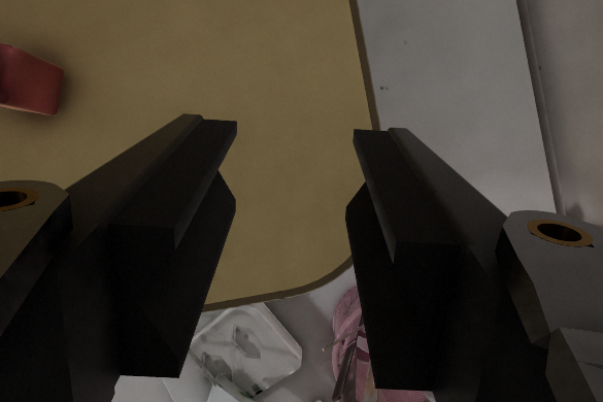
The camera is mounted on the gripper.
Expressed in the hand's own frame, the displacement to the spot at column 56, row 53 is 9.9 cm left, 1.7 cm up and 10.3 cm forward.
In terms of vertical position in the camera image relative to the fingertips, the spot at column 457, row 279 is further down.
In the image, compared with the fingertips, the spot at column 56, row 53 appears higher.
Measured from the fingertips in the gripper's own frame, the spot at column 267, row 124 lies 1.3 cm left, 1.1 cm down and 9.2 cm forward.
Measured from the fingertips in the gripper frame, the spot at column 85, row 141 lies 8.7 cm left, 1.7 cm down and 9.0 cm forward.
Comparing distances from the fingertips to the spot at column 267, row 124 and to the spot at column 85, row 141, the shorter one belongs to the spot at column 267, row 124.
